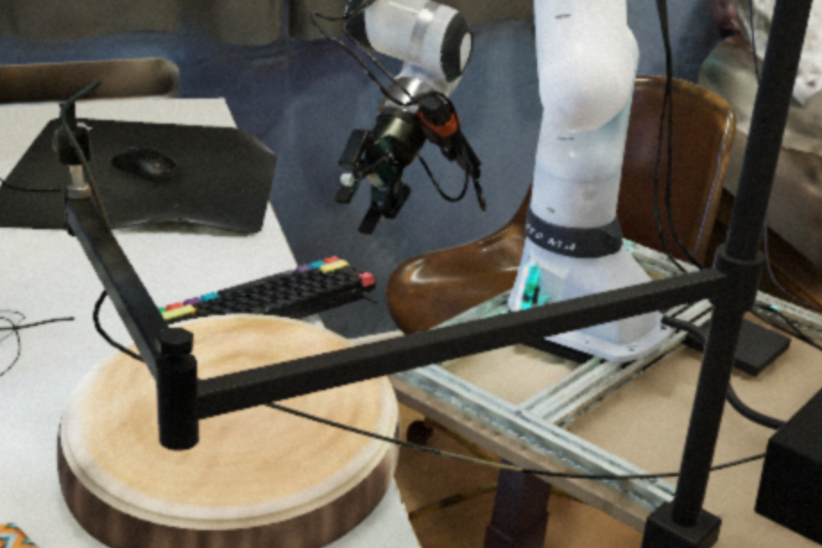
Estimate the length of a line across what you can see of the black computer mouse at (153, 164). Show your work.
Actual size ≈ 11.5 cm
Opposite edges: (111, 161), (180, 167)
Apparent size = sqrt((180 - 111)^2 + (167 - 161)^2) = 69 px
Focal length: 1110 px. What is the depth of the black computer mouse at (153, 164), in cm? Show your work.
Distance from the camera = focal length * actual size / apparent size = 1110 * 11.5 / 69 = 185.0 cm
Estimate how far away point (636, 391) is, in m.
1.382
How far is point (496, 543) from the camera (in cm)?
163.5
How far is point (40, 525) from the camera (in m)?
1.070
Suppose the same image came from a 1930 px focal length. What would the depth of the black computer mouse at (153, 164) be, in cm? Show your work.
Distance from the camera = focal length * actual size / apparent size = 1930 * 11.5 / 69 = 321.7 cm
